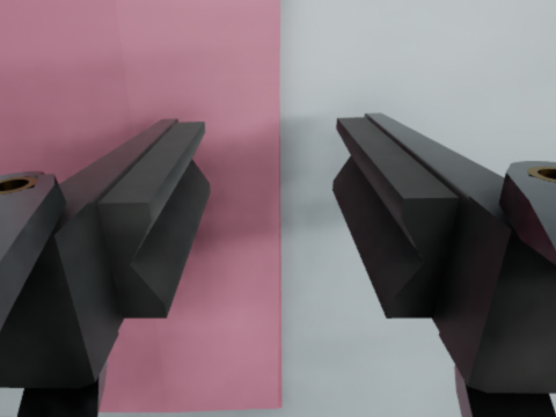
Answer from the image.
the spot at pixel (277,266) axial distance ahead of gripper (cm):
2.5
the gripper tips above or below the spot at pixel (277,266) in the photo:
above
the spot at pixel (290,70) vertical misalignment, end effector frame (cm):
2.0 up
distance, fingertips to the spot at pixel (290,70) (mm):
42
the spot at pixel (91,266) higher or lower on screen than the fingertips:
lower
